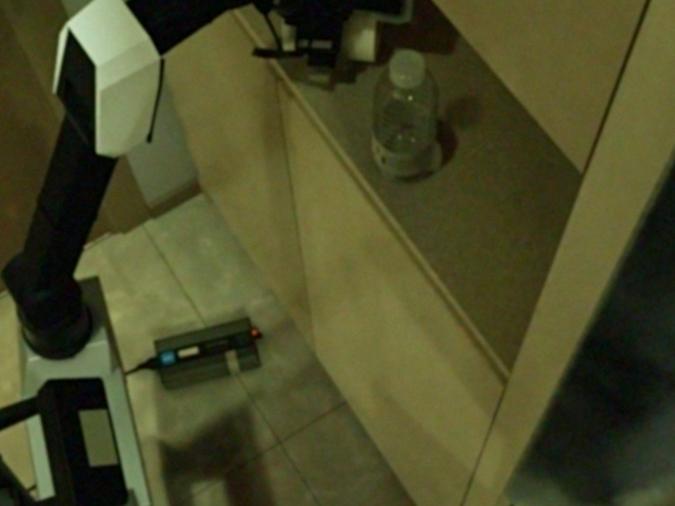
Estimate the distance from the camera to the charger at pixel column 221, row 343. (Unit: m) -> roughly 2.19 metres
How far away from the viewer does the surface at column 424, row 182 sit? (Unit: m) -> roughly 1.15 metres
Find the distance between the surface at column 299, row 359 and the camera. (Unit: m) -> roughly 2.23 metres
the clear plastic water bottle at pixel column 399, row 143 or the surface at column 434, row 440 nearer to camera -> the clear plastic water bottle at pixel column 399, row 143
